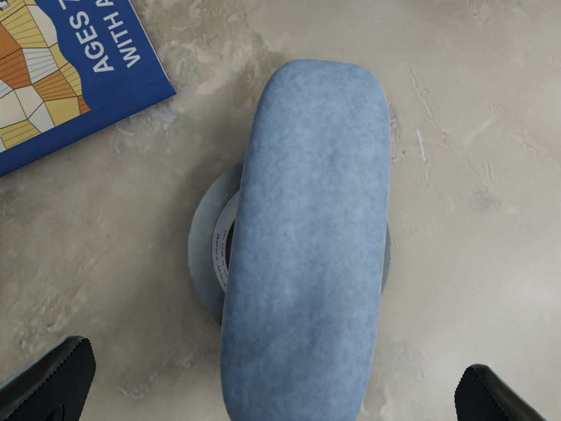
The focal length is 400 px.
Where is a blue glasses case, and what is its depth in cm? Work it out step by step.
Location: (286, 333)
Endpoints: (232, 235), (384, 251)
Apparent span = √((384 - 232)² + (251 - 235)²) = 153 px
Real span ≈ 6.2 cm
Depth = focal length × real span / apparent span = 400 × 6.2 / 153 = 16.2 cm
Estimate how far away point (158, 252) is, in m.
0.238
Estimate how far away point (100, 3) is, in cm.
22.9
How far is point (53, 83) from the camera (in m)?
0.228
